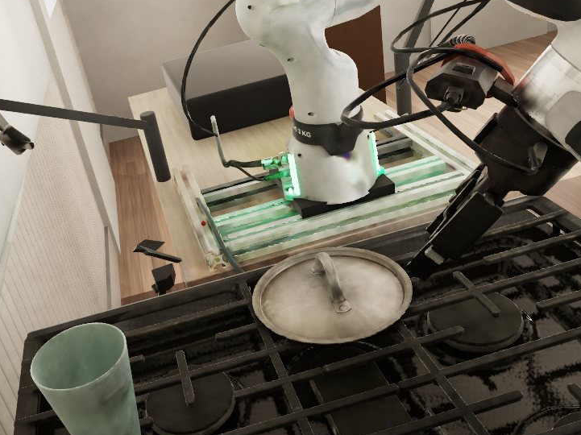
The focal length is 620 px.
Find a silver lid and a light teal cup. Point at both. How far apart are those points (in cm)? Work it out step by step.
Silver lid: pixel (368, 301), depth ≈ 73.1 cm
Light teal cup: pixel (91, 367), depth ≈ 61.8 cm
Offset across the image ≈ 31.1 cm
Depth offset = 73.1 − 61.8 = 11.3 cm
Straight-line distance = √(offset across the image² + depth offset²) = √(31.1² + 11.3²) = 33.1 cm
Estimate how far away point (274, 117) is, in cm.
157.1
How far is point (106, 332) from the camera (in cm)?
59.8
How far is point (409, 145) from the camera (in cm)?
123.8
